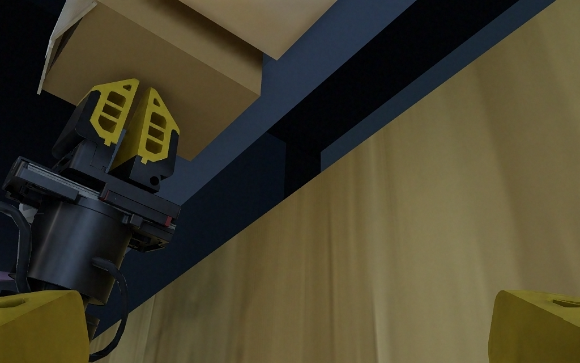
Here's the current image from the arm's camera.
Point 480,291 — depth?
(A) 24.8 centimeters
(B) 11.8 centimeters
A

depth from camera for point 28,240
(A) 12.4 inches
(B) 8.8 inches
A

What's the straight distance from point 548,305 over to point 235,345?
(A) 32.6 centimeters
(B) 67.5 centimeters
A

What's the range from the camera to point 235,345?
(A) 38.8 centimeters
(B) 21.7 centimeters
A

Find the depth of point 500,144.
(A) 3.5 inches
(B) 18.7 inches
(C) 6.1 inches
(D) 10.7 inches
D

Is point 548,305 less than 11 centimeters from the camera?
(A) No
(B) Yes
B

